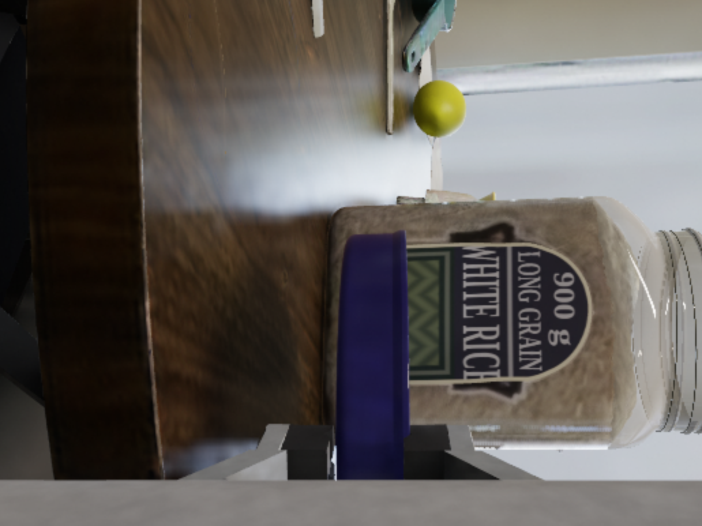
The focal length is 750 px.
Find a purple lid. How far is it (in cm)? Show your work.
Position in the image: (360, 443)
Edge pixels: (337, 354), (408, 354)
Apparent size = 408 - 337 = 71 px
True size ≈ 1.6 cm
Depth = focal length · true size / apparent size = 750 · 1.6 / 71 = 16.9 cm
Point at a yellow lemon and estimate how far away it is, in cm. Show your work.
Position in the image: (439, 109)
Edge pixels: (439, 80), (439, 137)
Apparent size = 137 - 80 = 57 px
True size ≈ 4.6 cm
Depth = focal length · true size / apparent size = 750 · 4.6 / 57 = 60.5 cm
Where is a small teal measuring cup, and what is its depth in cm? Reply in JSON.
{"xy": [432, 2], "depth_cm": 60.1}
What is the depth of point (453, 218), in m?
0.299
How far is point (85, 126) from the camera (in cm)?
15.4
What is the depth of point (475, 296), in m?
0.288
